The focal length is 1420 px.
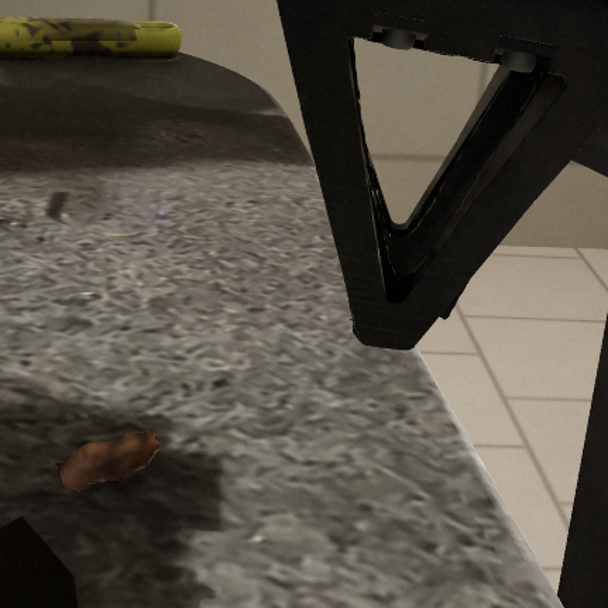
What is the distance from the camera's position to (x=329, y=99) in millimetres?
246

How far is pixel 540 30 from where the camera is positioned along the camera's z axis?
232 mm

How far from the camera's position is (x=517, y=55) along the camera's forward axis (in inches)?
9.36

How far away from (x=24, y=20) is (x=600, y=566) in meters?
0.396

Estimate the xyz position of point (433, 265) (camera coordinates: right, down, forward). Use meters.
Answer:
(0.024, -0.007, 0.265)

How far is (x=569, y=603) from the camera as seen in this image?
71.2cm

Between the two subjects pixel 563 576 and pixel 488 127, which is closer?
pixel 488 127

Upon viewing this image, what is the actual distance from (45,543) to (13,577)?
0.61 inches

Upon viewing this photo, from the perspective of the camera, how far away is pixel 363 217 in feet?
0.856

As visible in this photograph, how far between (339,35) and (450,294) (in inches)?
2.24

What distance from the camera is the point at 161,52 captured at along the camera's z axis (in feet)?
2.428

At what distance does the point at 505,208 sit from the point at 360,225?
0.087 ft

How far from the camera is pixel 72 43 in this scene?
2.370ft

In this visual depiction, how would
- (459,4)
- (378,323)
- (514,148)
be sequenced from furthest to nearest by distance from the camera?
(378,323) → (514,148) → (459,4)

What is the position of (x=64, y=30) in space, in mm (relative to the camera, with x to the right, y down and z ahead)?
(-122, -139, 720)

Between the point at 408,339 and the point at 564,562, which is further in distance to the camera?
the point at 564,562

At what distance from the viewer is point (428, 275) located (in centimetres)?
26.6

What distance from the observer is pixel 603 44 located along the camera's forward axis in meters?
0.233

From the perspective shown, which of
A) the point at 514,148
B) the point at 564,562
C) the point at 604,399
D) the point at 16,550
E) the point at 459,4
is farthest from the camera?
the point at 564,562

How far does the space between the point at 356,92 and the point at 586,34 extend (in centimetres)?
4.5

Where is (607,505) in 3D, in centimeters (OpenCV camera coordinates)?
(14.5, 9.6, 67.6)

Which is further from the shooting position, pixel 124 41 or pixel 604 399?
pixel 124 41
